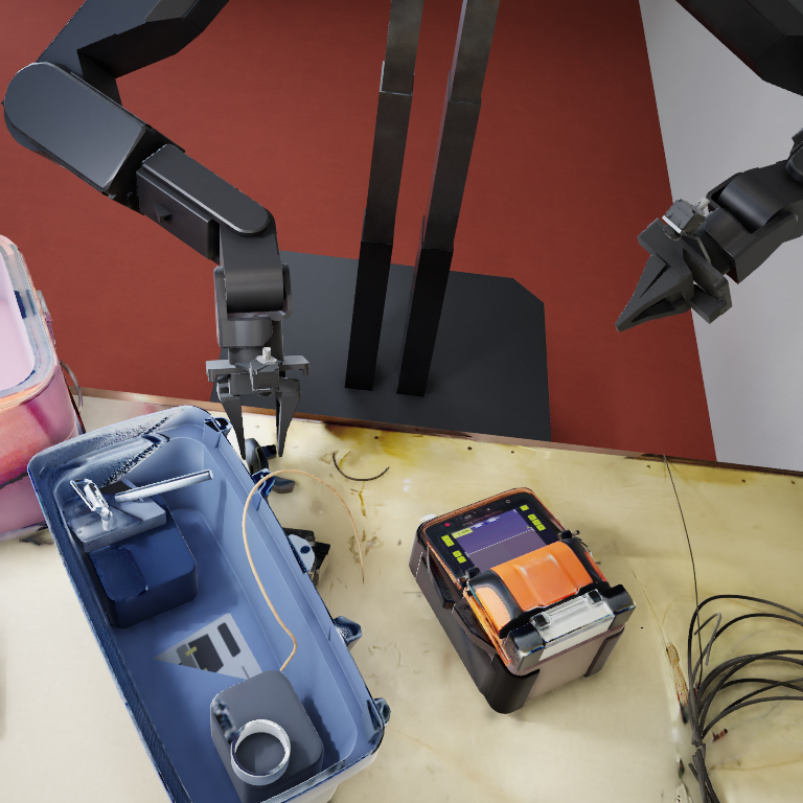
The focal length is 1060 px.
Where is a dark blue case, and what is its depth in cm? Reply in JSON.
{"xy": [139, 576], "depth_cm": 98.6}
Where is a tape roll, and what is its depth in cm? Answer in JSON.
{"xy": [261, 780], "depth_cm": 86.0}
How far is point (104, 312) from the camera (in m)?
2.276
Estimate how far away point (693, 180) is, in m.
2.595
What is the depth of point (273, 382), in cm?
100.0
